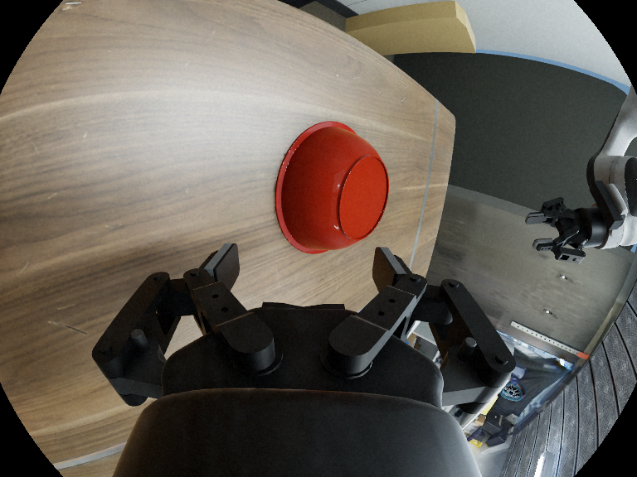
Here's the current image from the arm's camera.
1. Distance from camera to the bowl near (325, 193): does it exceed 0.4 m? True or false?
false
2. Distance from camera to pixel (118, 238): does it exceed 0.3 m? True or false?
false
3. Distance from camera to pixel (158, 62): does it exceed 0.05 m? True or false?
true
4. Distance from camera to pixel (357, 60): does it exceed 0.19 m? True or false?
true
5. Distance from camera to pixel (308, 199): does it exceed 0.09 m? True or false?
true
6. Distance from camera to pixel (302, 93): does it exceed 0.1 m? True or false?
true
